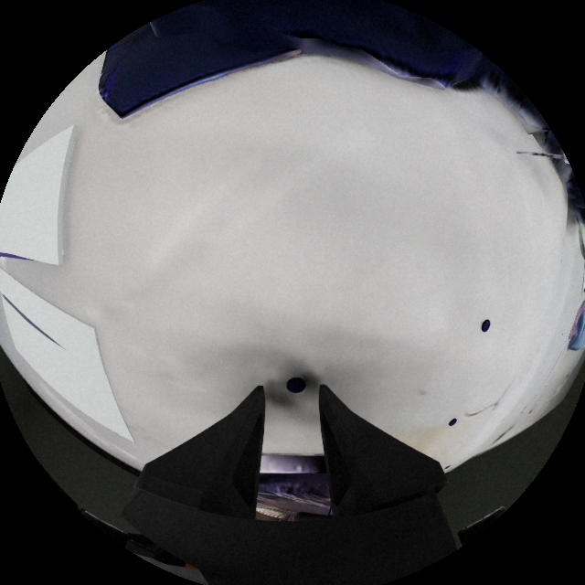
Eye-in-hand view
How far is the surface at (78,353) from me, looking through this camera?
Answer:
10.0 cm
Camera distance of the surface at (76,384)?
Answer:
11.2 cm
Distance from camera to the white fabric sheet at (63,356) minus distance to the navy garment at (198,75): what is it?
Answer:
4.6 cm
Find how much deeper the surface at (70,366) is than the surface at (383,495) in this image.
Answer:
8.0 cm
So which is further, the surface at (193,496) or the surface at (259,490)?
Answer:
the surface at (259,490)
Distance of the surface at (76,320) from the lens?
Answer:
9.2 cm
